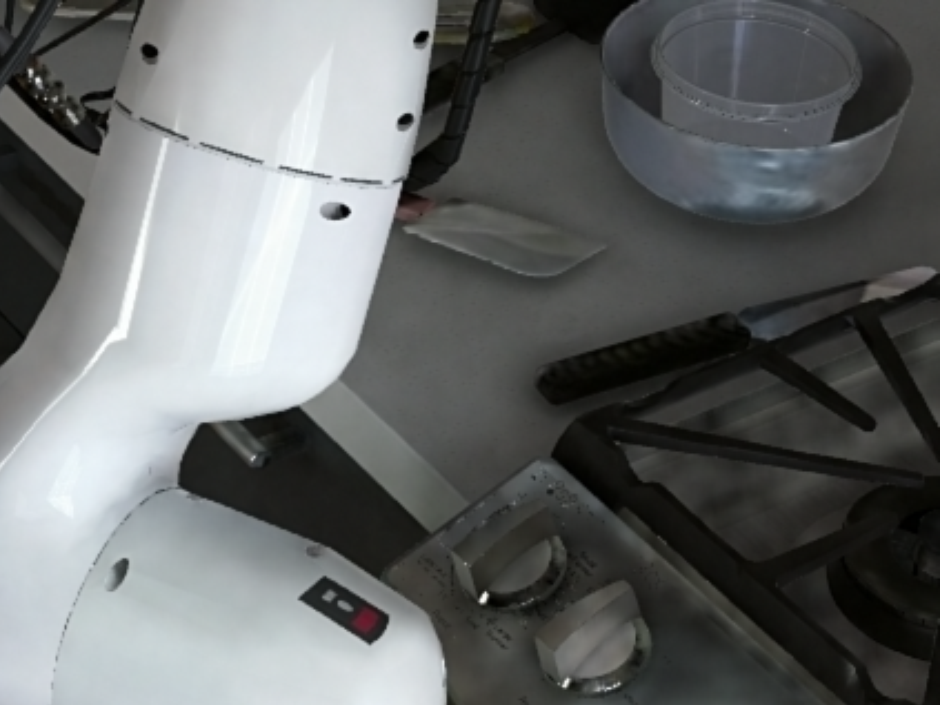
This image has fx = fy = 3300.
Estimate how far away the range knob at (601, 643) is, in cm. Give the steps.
Real span ≈ 5.3 cm
Opposite edges: (544, 672), (644, 622)
Span in the image = √((644 - 544)² + (672 - 622)²) = 112 px
Distance from the camera = focal length · real span / span in the image = 3300 · 5.3 / 112 = 156.2 cm
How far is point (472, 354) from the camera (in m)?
1.753
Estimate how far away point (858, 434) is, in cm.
174.2
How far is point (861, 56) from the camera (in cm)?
191.5
